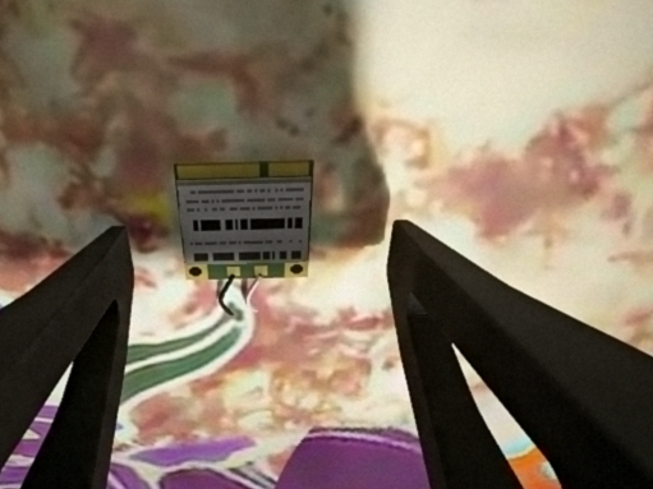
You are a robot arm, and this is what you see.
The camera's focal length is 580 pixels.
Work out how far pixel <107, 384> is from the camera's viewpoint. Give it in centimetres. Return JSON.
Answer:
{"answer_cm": 9.7}
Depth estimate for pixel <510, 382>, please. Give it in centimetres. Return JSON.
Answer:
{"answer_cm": 7.3}
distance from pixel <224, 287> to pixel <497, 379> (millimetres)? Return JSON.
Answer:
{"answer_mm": 67}
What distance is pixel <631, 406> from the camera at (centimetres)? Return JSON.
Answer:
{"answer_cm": 6.0}
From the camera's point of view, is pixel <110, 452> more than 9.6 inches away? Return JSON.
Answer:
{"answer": false}
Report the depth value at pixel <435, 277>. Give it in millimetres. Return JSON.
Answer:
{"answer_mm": 93}
